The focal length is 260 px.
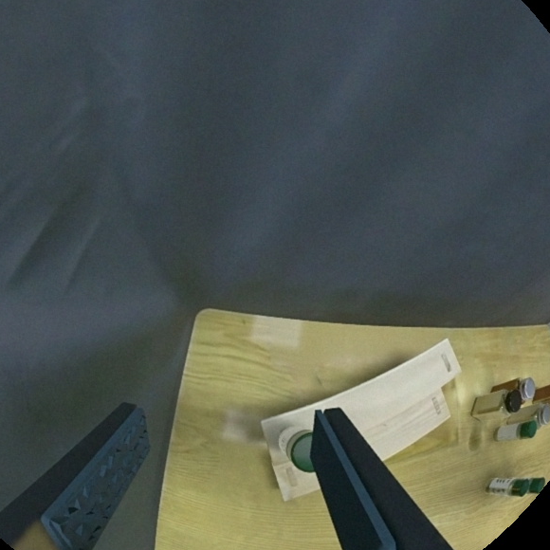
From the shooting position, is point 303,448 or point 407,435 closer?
point 303,448

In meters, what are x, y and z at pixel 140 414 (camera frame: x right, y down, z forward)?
(-0.041, 0.045, 0.065)

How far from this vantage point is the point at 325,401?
278 millimetres

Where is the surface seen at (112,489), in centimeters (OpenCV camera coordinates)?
(-3.7, 5.5, 3.9)

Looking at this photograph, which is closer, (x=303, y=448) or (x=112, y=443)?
(x=112, y=443)

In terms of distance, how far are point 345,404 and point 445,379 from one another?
6.18 inches

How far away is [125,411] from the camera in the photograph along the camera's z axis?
62 mm

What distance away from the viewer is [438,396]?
1.108ft

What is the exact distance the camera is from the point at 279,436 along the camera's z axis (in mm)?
254

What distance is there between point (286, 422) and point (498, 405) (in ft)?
1.266

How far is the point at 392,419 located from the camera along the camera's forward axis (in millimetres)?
322

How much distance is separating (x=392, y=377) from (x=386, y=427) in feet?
0.314

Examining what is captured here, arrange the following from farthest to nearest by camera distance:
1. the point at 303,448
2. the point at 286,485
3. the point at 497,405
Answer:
the point at 497,405, the point at 286,485, the point at 303,448

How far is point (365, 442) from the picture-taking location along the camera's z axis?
5.4 cm

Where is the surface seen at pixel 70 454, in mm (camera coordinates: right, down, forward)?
(-45, 43, 36)

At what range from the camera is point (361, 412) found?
272 mm

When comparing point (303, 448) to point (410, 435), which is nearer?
point (303, 448)

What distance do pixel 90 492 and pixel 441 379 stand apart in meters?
0.392

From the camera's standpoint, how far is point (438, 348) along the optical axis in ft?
1.040

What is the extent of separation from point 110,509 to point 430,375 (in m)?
0.373

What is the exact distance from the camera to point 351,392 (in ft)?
0.936

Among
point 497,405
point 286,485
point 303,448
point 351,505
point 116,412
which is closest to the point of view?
point 351,505
